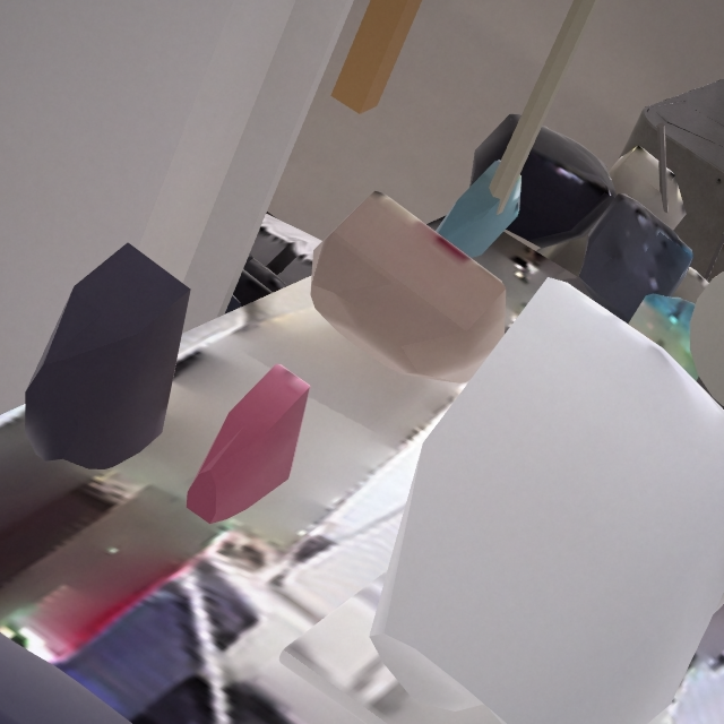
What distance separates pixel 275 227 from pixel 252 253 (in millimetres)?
43

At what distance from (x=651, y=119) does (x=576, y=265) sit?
65.46 inches

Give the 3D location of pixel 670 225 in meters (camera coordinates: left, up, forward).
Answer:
(-0.255, 0.113, 2.243)

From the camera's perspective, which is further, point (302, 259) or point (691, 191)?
point (691, 191)

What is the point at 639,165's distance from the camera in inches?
87.76

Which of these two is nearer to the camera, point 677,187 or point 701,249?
point 677,187

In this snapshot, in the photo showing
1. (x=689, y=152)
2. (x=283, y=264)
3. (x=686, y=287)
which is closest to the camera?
(x=686, y=287)

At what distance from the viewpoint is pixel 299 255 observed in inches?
102.27

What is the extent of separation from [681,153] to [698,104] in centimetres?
16.7

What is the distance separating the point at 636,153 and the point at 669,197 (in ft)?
0.15

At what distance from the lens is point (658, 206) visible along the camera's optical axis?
2.23m

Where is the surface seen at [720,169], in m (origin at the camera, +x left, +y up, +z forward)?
(-0.504, 0.271, 3.811)

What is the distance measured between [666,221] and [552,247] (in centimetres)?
10.3

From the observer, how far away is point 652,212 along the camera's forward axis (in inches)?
87.79

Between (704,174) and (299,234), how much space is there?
131.2cm

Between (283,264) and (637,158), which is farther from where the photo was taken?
(283,264)

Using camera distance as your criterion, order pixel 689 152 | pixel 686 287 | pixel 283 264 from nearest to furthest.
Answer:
pixel 686 287 → pixel 283 264 → pixel 689 152

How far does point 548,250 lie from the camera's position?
2286mm

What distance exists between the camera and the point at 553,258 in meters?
2.25

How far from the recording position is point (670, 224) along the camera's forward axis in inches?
88.29

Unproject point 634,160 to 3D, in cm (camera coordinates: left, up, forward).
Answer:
(-22.4, 16.6, 223.0)

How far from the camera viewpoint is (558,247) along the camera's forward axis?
89.38 inches

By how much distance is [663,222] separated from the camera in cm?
223.8
